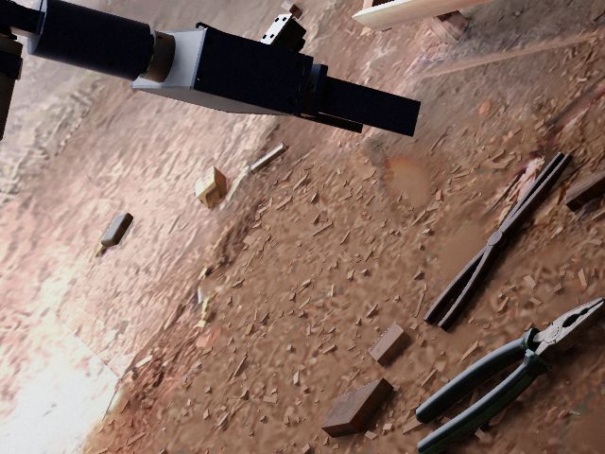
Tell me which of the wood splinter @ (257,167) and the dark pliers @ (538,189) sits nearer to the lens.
The dark pliers.
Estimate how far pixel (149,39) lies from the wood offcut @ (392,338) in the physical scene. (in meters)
Approx. 0.33 m.
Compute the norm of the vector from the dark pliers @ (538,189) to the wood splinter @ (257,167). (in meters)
Approx. 0.51 m.
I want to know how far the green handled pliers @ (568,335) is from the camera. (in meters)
Approx. 1.28 m.
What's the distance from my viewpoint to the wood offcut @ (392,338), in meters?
Approx. 1.47 m.
